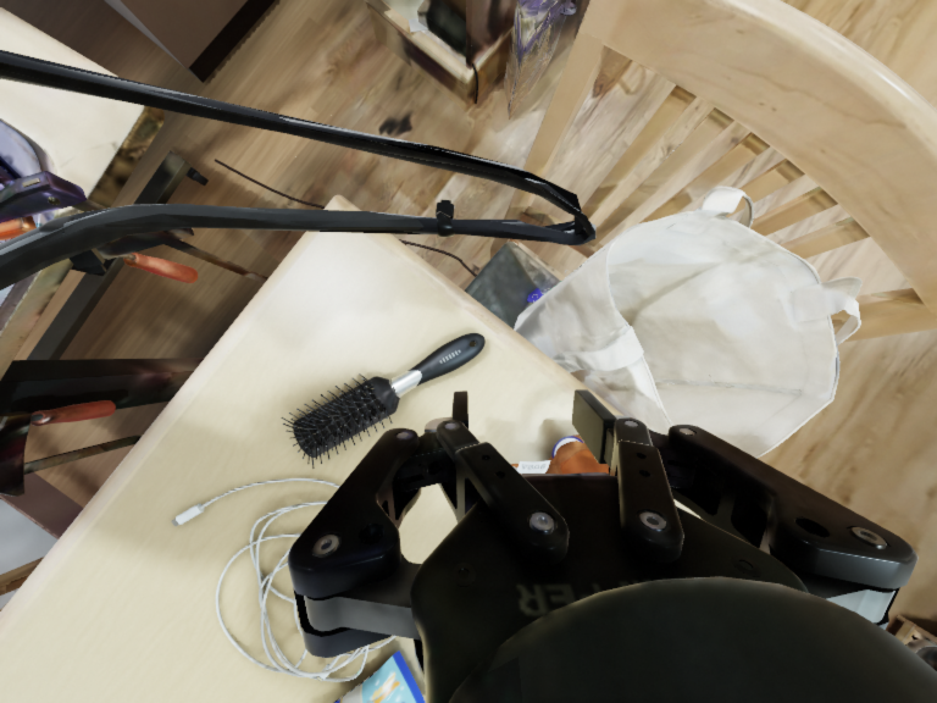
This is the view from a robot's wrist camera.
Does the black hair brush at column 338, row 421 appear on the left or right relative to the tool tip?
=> Left
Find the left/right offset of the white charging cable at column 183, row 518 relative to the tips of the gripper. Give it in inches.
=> 13.1 inches to the left
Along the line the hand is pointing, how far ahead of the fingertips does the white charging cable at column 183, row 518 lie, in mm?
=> Around 108 millimeters
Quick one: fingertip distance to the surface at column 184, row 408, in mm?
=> Around 375 millimeters
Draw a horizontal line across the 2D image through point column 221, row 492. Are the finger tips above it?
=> Yes
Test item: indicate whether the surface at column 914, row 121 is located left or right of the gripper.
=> Right
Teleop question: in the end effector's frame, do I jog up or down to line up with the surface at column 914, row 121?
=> Up
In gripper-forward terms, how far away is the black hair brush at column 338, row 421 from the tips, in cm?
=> Around 12.9 centimeters
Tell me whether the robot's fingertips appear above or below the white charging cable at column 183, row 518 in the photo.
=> Above
